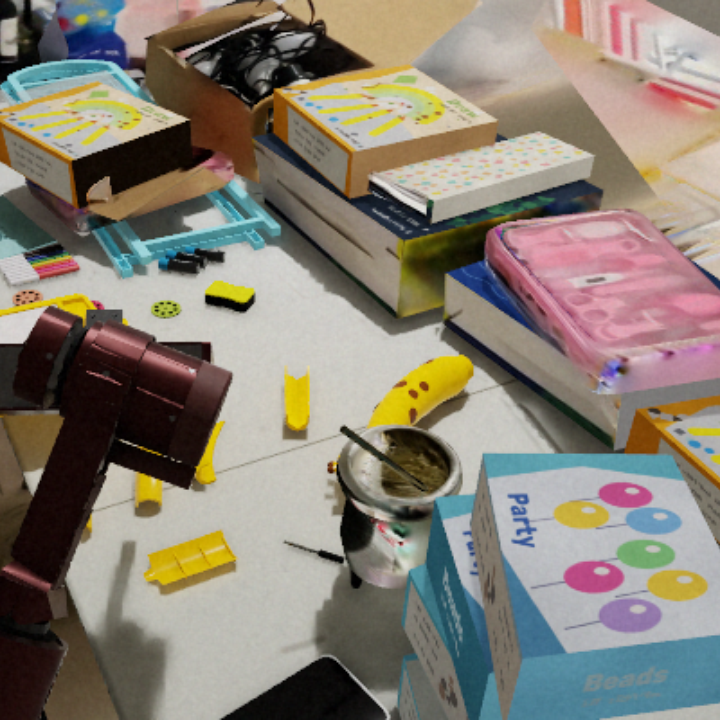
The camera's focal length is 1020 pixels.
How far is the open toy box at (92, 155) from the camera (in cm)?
127.2
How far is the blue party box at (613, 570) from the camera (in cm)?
58.2
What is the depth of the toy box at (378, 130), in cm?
124.3
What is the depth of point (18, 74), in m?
1.66
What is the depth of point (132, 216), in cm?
127.2
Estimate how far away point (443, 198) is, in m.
1.11
